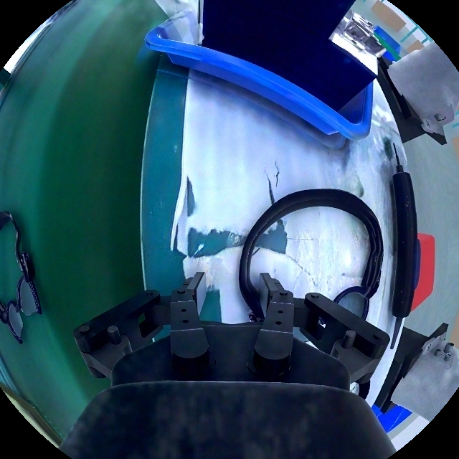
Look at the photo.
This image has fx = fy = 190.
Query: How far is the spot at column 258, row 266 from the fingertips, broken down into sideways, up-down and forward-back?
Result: Right: 0.9 in, up: 0.4 in, forward: 0.7 in.
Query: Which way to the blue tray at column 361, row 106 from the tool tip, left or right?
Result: Right.
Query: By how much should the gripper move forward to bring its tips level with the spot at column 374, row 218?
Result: 1.0 in.
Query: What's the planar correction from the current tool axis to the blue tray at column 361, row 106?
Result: Right: 5.1 in, up: 6.6 in.
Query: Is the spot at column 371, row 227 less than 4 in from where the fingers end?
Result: Nope.
